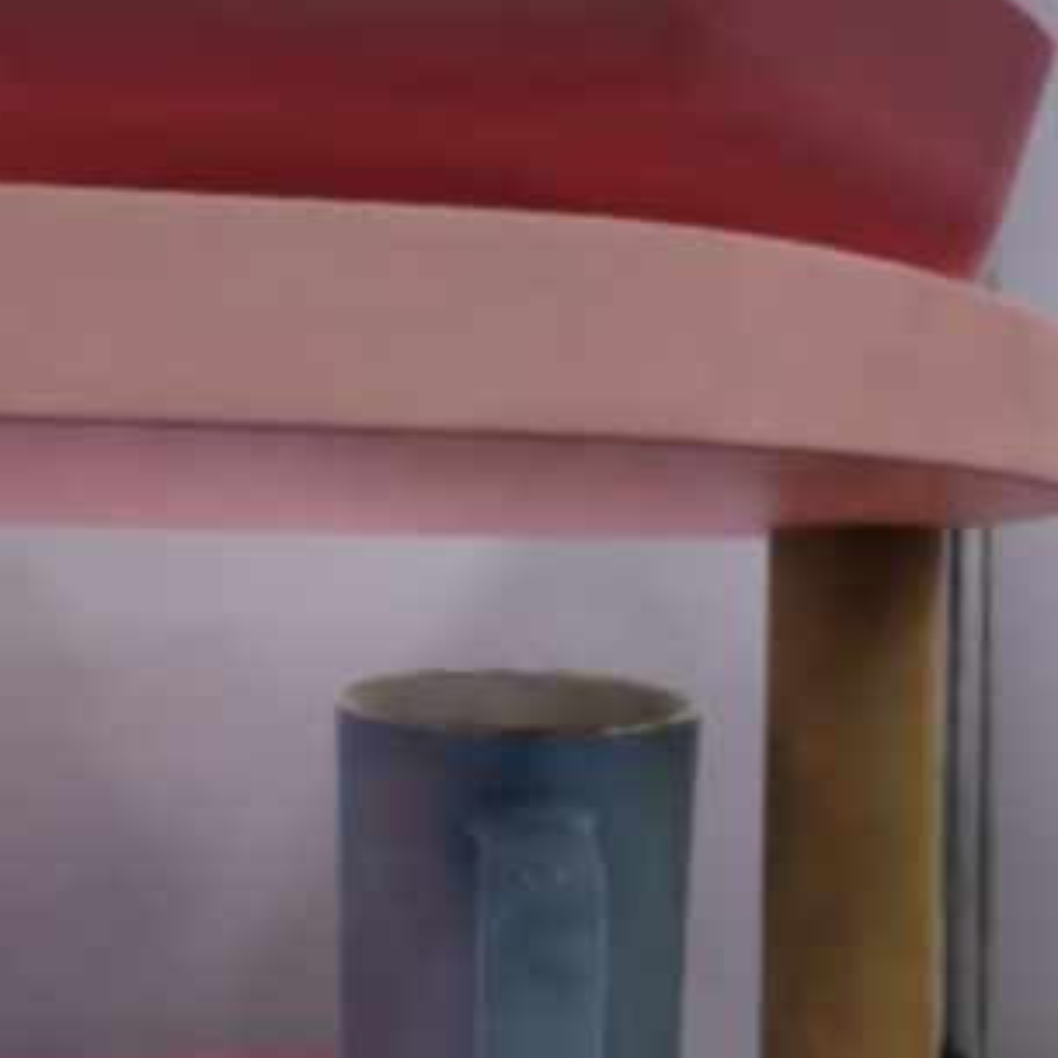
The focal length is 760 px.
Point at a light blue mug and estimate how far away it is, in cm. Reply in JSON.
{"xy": [565, 927], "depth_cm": 10.3}
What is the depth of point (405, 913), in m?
0.146
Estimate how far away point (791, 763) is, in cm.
13.6
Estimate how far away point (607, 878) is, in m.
0.143
